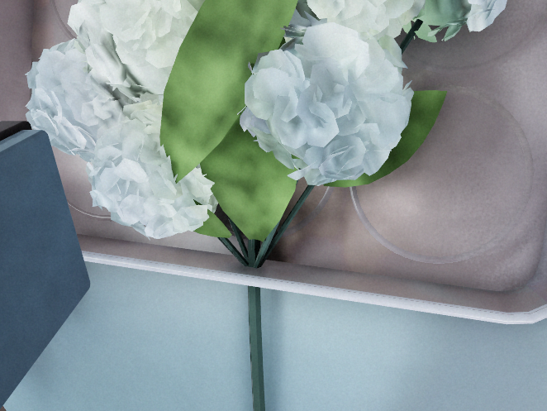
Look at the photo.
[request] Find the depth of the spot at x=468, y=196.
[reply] 21.1 centimetres
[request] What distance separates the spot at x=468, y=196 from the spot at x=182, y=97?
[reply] 14.1 centimetres
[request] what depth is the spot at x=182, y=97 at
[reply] 17.4 centimetres
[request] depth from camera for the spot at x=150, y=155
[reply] 18.6 centimetres
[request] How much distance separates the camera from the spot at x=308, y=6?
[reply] 14.5 centimetres
